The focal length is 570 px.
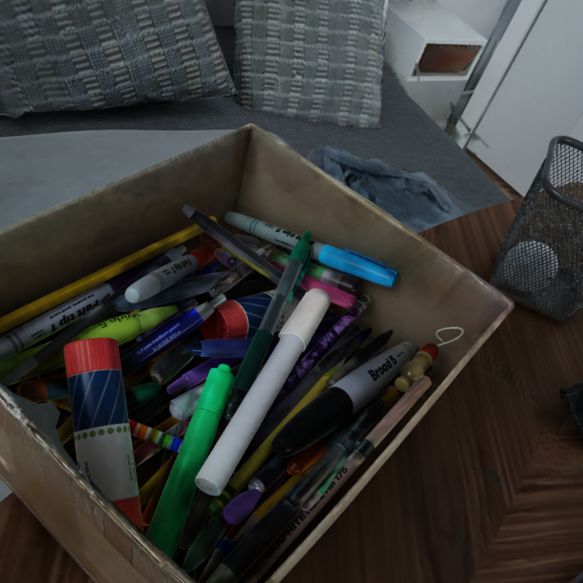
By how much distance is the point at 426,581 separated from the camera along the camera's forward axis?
1.011ft

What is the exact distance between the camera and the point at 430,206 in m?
1.327

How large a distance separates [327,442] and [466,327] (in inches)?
4.64

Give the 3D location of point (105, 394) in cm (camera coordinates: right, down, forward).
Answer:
(-8.9, 5.0, 26.8)

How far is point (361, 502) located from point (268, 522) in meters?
0.099

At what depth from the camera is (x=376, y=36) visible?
5.296 feet

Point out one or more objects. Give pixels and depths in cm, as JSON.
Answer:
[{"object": "green pen", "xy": [255, 355], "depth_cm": 31.4}, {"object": "mesh pen cup", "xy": [543, 300], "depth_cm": 47.6}, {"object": "long white marker", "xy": [210, 470], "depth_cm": 25.7}, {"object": "cushion", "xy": [314, 4], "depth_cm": 150.3}]

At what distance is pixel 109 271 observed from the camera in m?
0.321

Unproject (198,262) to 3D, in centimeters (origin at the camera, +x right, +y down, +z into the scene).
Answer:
(-6.0, -1.8, 36.2)

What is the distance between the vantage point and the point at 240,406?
28.8 cm

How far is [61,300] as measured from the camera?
0.301 meters

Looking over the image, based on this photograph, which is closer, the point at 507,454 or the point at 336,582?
the point at 336,582

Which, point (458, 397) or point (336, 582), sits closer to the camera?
point (336, 582)

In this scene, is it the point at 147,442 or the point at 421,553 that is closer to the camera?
the point at 147,442

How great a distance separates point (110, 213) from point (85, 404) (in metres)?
0.111

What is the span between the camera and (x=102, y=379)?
26.9 centimetres

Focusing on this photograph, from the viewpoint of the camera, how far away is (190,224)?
390 mm

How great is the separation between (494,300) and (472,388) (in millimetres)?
111
